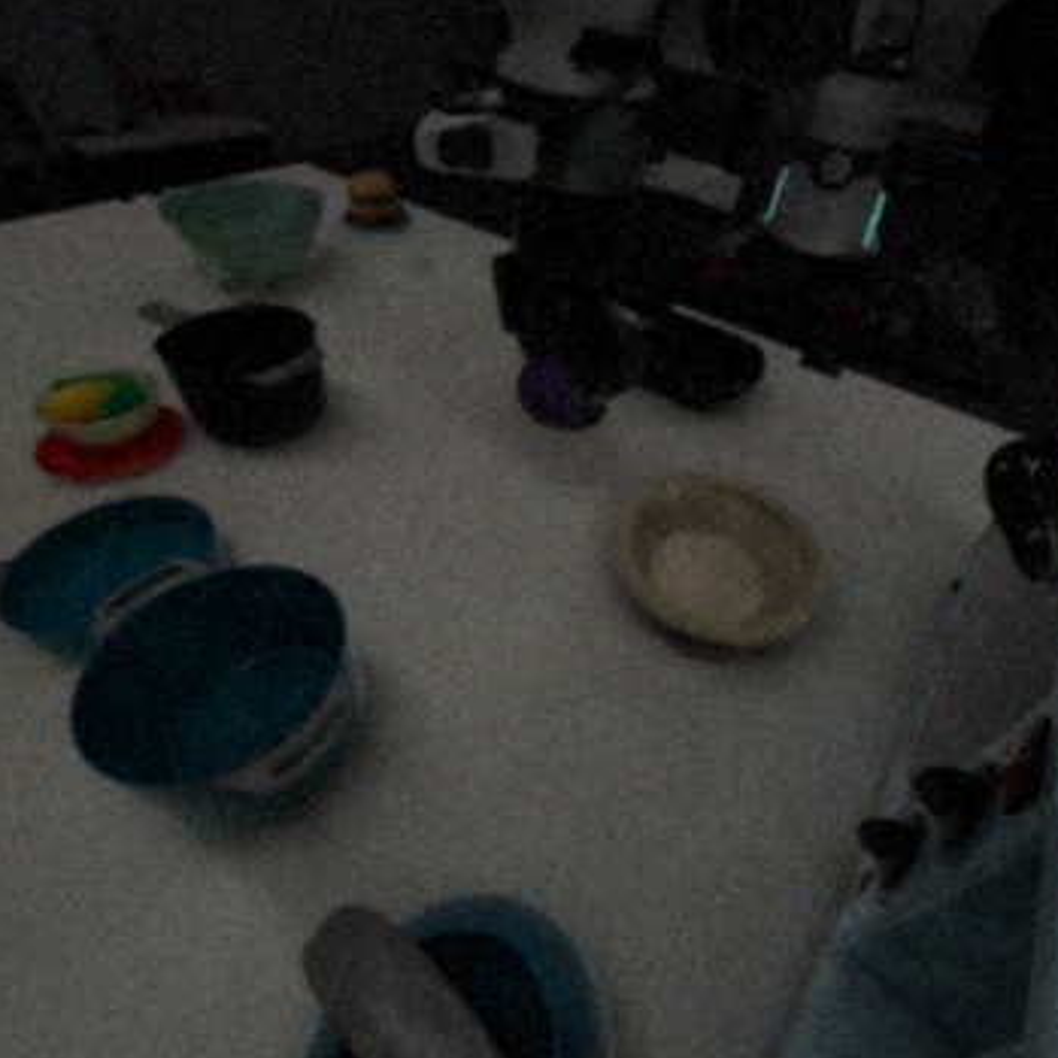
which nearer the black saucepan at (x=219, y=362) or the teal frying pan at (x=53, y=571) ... teal frying pan
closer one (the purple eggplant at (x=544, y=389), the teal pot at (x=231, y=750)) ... teal pot
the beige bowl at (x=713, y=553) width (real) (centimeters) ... 16
